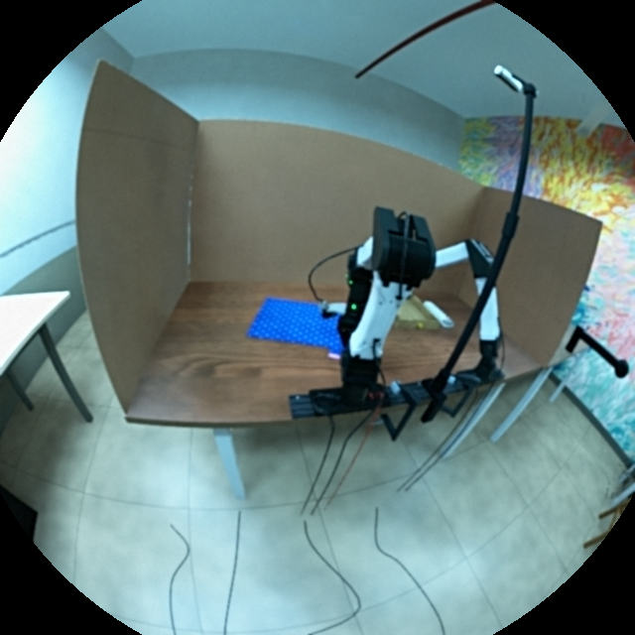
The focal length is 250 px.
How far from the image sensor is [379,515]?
0.903 meters

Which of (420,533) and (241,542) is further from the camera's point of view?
(420,533)

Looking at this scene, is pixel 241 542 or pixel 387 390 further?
pixel 241 542

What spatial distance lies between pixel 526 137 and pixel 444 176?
36.93 inches

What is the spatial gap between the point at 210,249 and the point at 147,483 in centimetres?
118.6

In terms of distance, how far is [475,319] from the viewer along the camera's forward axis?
49.9 centimetres

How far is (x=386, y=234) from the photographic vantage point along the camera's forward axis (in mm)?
347

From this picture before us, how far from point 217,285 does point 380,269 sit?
923mm

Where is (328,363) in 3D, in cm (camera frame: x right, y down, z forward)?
(3.4, 13.7, 73.2)

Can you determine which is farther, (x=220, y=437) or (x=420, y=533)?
(x=420, y=533)

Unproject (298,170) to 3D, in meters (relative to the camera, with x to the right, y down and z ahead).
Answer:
(-0.084, -0.639, 0.952)

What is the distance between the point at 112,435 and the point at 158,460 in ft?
1.157

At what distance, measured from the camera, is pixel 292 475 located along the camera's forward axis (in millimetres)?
1062

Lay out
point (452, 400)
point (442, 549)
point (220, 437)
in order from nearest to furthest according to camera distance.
point (220, 437) → point (442, 549) → point (452, 400)

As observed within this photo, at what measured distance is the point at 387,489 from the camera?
1033mm

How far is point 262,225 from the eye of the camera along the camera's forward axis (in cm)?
104.8

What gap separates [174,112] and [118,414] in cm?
155.5

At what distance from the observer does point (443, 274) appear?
1.418 metres

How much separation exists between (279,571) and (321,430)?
2.711 ft

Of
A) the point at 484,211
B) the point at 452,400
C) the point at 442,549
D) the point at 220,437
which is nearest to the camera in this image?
the point at 220,437

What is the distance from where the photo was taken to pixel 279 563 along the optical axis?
66.1cm

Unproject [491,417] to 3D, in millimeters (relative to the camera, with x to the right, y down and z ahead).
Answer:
(1355, 776, 1507)

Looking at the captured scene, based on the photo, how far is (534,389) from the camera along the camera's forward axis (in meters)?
1.056
